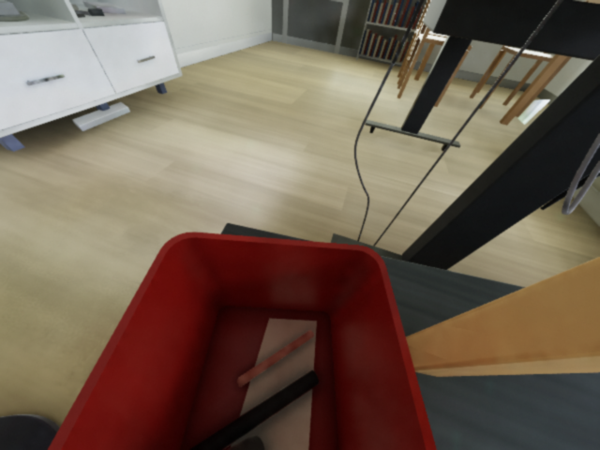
how much further is the cabinet drawer near (138, 42) than the black rod near (223, 437) from the cam
About 39.3 in
Which is further into the scene, the spot at pixel (423, 168) or the pink rod near (279, 353)?
The spot at pixel (423, 168)
Please determine whether the spot at pixel (496, 292) is closer to the camera than the spot at pixel (499, 396).
No
Checking: how far is the spot at pixel (119, 393) from my camera right now?
About 3.3 in
Compute the norm of the vector from the pink rod near (279, 353) to the cabinet drawer near (138, 42).
About 68.2 in
How far is the spot at pixel (510, 20) from where the picture was taken?
About 20.9 in
Check whether the distance from the camera to the spot at pixel (168, 358) is below 2.1 in.
No
How far is the spot at pixel (525, 141) from where the picture was taken?
About 13.7 in
